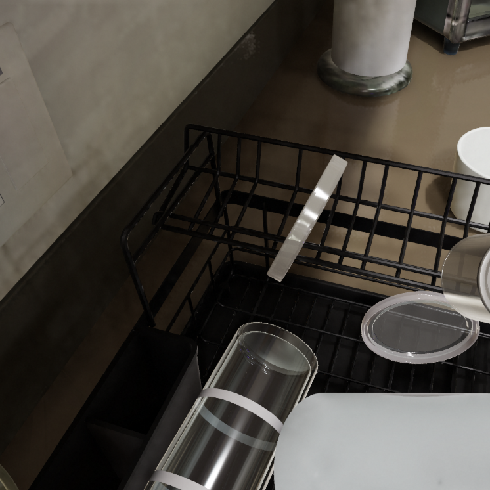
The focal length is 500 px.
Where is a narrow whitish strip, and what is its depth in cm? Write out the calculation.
Position in the image: (284, 262)
Edge pixels: (274, 278), (341, 158)
Size in pixels = sqrt((341 - 274)^2 + (278 - 158)^2) = 137 px
Physical size: about 8.0 cm
Depth = focal length * physical size / size in pixels = 500 * 8.0 / 137 = 29.2 cm
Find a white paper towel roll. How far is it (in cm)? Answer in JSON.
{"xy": [374, 35], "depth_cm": 71.3}
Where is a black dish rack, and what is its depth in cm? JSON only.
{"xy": [328, 307], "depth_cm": 48.3}
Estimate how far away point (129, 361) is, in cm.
31.8
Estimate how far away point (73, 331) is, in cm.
43.8
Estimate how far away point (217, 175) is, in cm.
35.6
